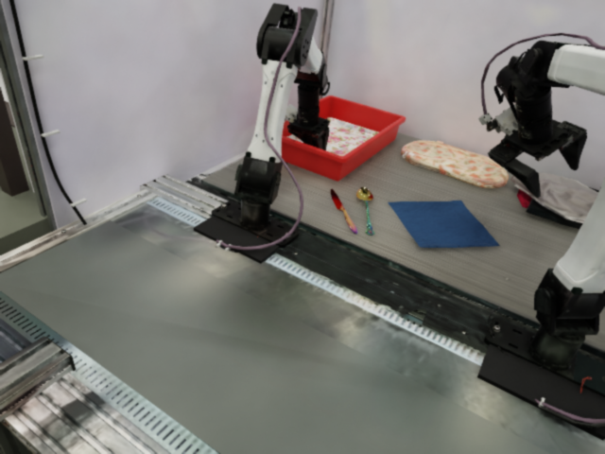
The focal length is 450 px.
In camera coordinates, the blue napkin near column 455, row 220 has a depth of 42.9 inches.
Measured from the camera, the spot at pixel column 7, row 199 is 38.6 inches away.
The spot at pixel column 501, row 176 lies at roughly 50.1 inches from the camera.
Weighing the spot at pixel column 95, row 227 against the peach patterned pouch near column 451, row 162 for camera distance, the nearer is the spot at pixel column 95, row 227.
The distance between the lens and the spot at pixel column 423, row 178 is 50.1 inches.
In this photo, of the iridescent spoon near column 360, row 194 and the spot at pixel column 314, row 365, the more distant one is the iridescent spoon near column 360, row 194.
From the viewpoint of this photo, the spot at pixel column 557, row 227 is 43.9 inches away.
